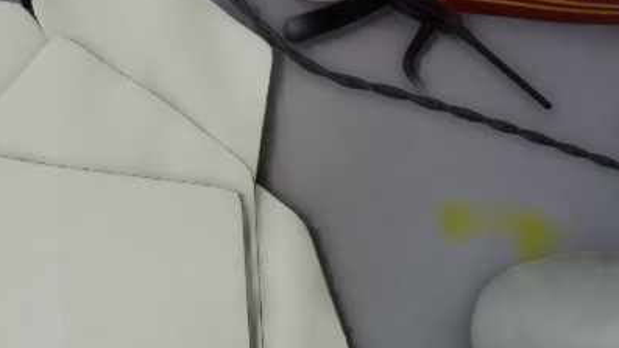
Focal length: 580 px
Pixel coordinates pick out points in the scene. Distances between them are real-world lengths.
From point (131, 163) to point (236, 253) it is 0.070 meters.
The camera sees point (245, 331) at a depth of 0.276 meters.
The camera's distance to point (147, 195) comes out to 0.285 meters.
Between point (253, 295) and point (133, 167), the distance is 0.088 meters.
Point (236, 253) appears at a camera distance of 0.287 meters.
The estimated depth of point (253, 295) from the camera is 0.289 meters.
